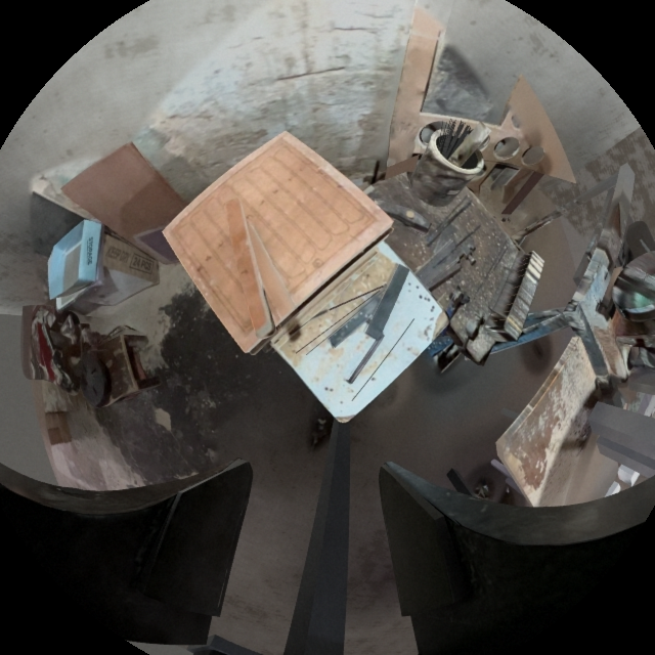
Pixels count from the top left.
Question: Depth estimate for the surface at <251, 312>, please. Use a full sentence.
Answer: The camera's distance to the surface at <251, 312> comes out to 272 mm.

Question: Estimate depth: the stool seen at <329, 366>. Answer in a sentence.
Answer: The camera is separated from the stool seen at <329, 366> by 421 mm.

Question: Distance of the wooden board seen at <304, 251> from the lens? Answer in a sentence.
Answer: The wooden board seen at <304, 251> sits 289 mm from the camera.

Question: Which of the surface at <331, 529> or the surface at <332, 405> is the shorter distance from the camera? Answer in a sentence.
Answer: From the camera's viewpoint, the closer of the surface at <331, 529> and the surface at <332, 405> is the surface at <331, 529>.

